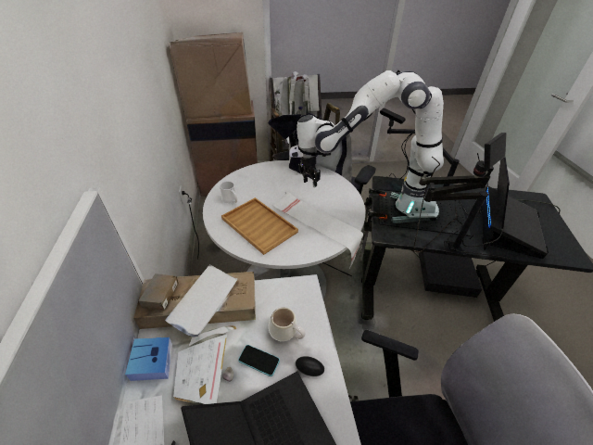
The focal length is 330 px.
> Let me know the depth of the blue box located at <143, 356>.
1.14 m
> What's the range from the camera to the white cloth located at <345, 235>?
1.65 m
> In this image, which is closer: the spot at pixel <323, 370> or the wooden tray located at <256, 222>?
The spot at pixel <323, 370>
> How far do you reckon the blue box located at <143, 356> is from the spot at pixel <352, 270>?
1.63 m
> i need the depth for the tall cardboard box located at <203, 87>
2.44 m
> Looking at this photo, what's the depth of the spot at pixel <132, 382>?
1.13 m
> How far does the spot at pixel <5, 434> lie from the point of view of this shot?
0.60 m
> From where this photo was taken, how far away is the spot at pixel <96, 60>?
1.19 m
